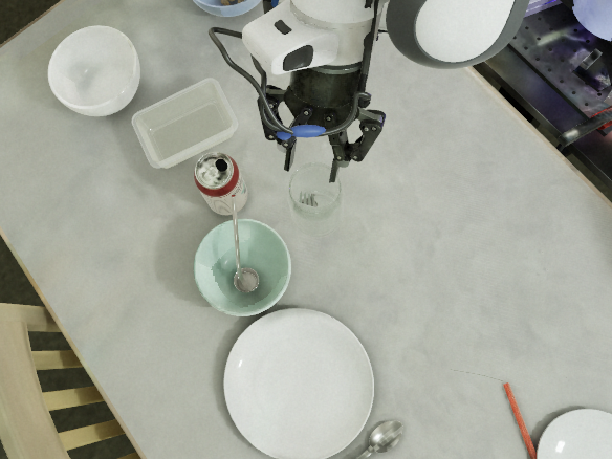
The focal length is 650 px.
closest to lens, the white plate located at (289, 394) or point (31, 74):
the white plate located at (289, 394)
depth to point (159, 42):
43 inches
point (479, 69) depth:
73 inches
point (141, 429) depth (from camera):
36 inches
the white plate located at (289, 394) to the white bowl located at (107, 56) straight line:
25 inches
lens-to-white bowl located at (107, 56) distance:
42 inches
